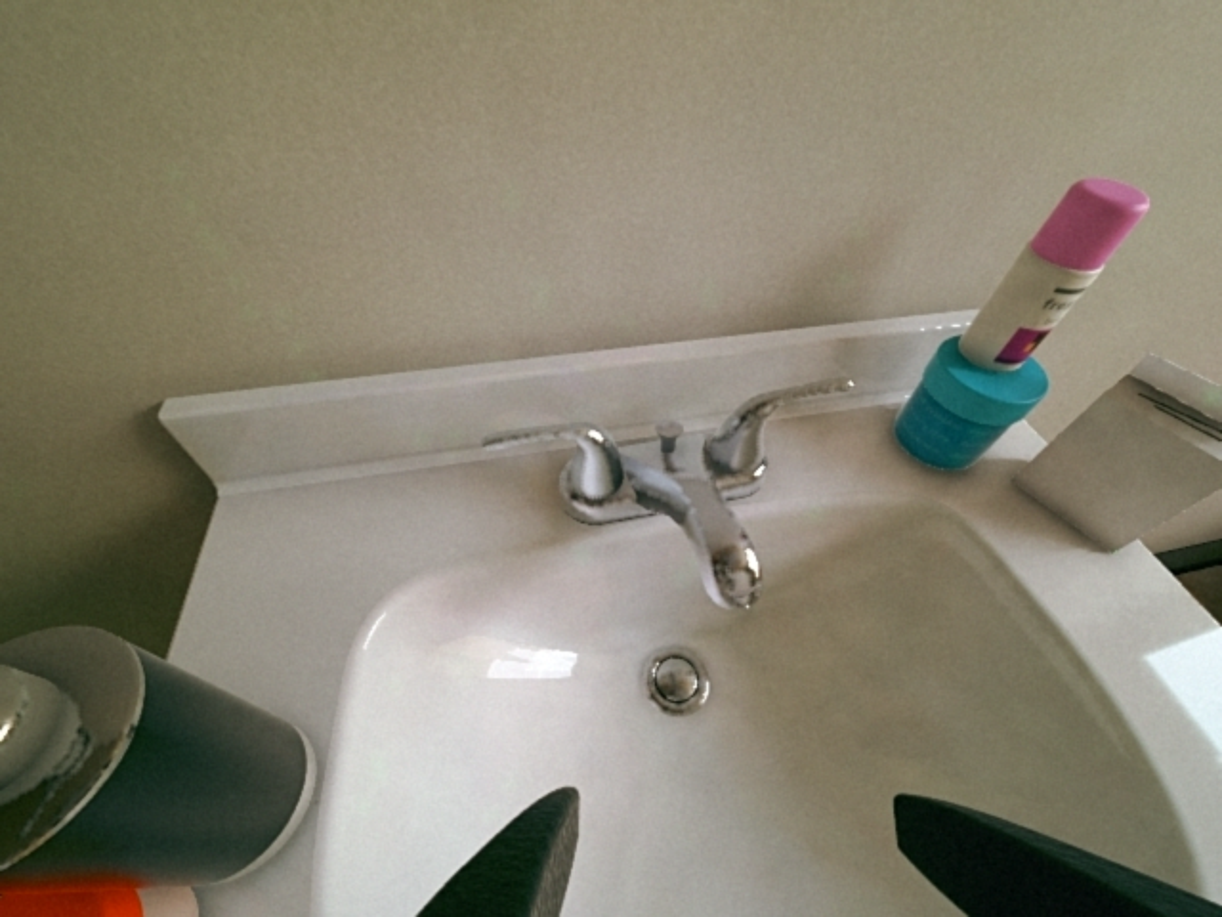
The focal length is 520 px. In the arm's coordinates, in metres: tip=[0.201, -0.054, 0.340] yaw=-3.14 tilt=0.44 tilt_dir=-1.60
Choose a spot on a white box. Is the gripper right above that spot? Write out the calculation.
White box: pixel (1108, 470)
Where the gripper would land: (651, 853)
Offset right in the image ~ 0.280 m
Offset up in the image ~ 0.188 m
Image right, in the arm's axes = (cos(yaw), sin(yaw)) = (cos(-3.14), sin(-3.14)) = (-1.000, -0.002)
Image up, in the arm's axes = (-sin(yaw), cos(yaw)) = (0.002, -1.000)
Move = offset right * image right + offset up * image up = 0.280 * (-1.000, -0.002) + 0.188 * (0.002, -1.000) = (-0.280, -0.189) m
New position = tip + move = (0.201, -0.054) + (-0.280, -0.189) = (-0.079, -0.243) m
Distance to move = sqrt((-0.280)**2 + (-0.189)**2) = 0.338 m
Lined up (within 0.02 m)? 0.338 >= 0.02, so no
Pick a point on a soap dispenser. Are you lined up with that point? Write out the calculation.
Soap dispenser: pixel (146, 740)
Where the gripper would land: (651, 853)
Offset right in the image ~ -0.170 m
Offset up in the image ~ 0.020 m
Image right, in the arm's axes = (cos(yaw), sin(yaw)) = (cos(-3.14), sin(-3.14)) = (-1.000, -0.002)
Image up, in the arm's axes = (-sin(yaw), cos(yaw)) = (0.002, -1.000)
Move = offset right * image right + offset up * image up = -0.170 * (-1.000, -0.002) + 0.020 * (0.002, -1.000) = (0.170, -0.020) m
New position = tip + move = (0.201, -0.054) + (0.170, -0.020) = (0.371, -0.074) m
Distance to move = sqrt(0.170**2 + (-0.020)**2) = 0.171 m
Lined up (within 0.02 m)? 0.171 >= 0.02, so no
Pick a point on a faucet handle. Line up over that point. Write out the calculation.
Faucet handle: pixel (745, 447)
Where the gripper would land: (651, 853)
Offset right in the image ~ 0.056 m
Offset up in the image ~ 0.205 m
Image right, in the arm's axes = (cos(yaw), sin(yaw)) = (cos(-3.14), sin(-3.14)) = (-1.000, -0.002)
Image up, in the arm's axes = (-sin(yaw), cos(yaw)) = (0.002, -1.000)
Move = offset right * image right + offset up * image up = 0.056 * (-1.000, -0.002) + 0.205 * (0.002, -1.000) = (-0.056, -0.205) m
New position = tip + move = (0.201, -0.054) + (-0.056, -0.205) = (0.145, -0.259) m
Distance to move = sqrt((-0.056)**2 + (-0.205)**2) = 0.213 m
Lined up already (within 0.02 m)? 0.213 >= 0.02, so no
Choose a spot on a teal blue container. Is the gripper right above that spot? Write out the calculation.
Teal blue container: pixel (928, 421)
Where the gripper would land: (651, 853)
Offset right in the image ~ 0.192 m
Offset up in the image ~ 0.239 m
Image right, in the arm's axes = (cos(yaw), sin(yaw)) = (cos(-3.14), sin(-3.14)) = (-1.000, -0.002)
Image up, in the arm's axes = (-sin(yaw), cos(yaw)) = (0.002, -1.000)
Move = offset right * image right + offset up * image up = 0.192 * (-1.000, -0.002) + 0.239 * (0.002, -1.000) = (-0.192, -0.239) m
New position = tip + move = (0.201, -0.054) + (-0.192, -0.239) = (0.009, -0.293) m
Distance to move = sqrt((-0.192)**2 + (-0.239)**2) = 0.307 m
Lined up (within 0.02 m)? 0.307 >= 0.02, so no
